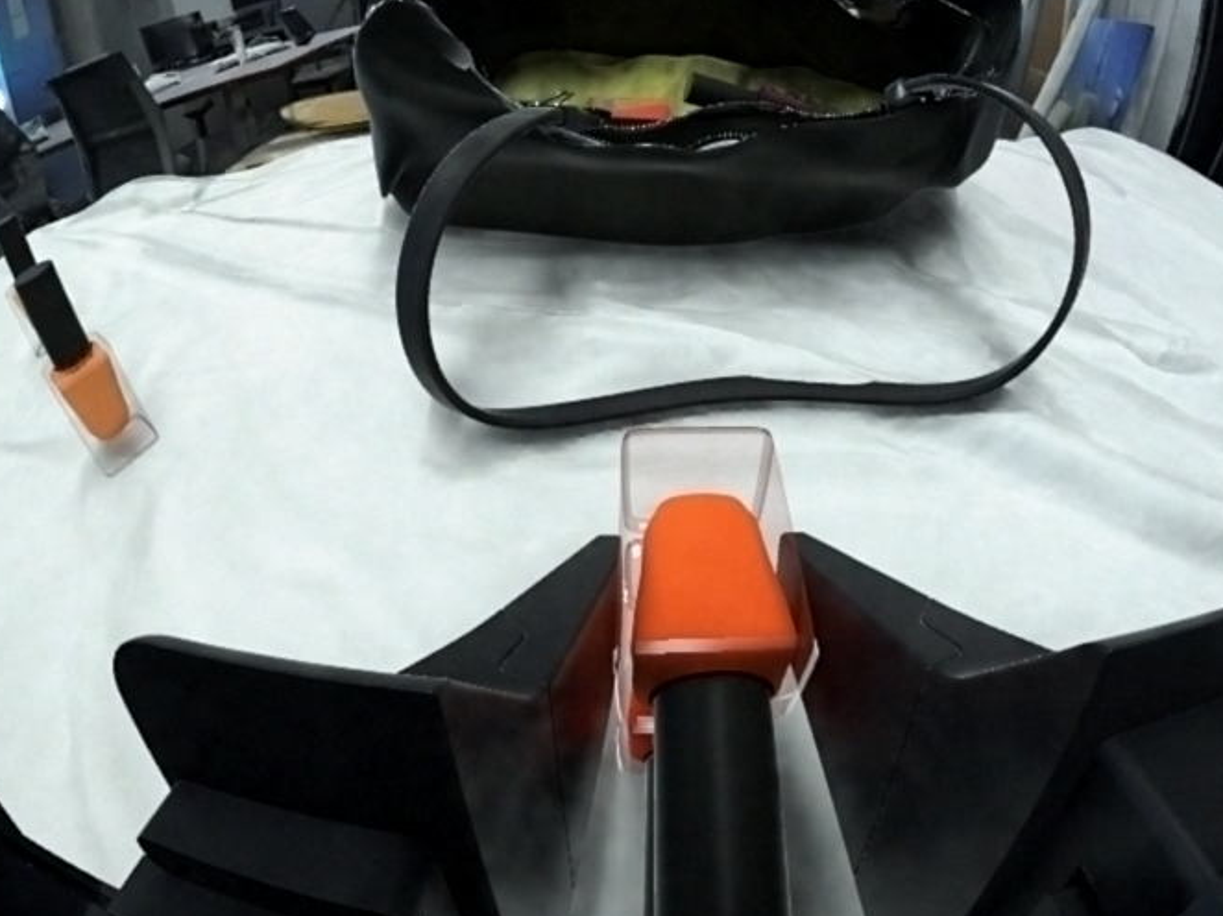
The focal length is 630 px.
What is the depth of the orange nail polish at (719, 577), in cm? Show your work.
Physical size ≈ 2.6 cm
Edge pixels: (617, 577), (803, 577)
Size in the image = 803 − 617 = 186 px
Depth = focal length × physical size ÷ size in the image = 630 × 2.6 ÷ 186 = 8.8 cm
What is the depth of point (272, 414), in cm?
20.4
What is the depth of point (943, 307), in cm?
24.4
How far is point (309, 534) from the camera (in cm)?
16.4
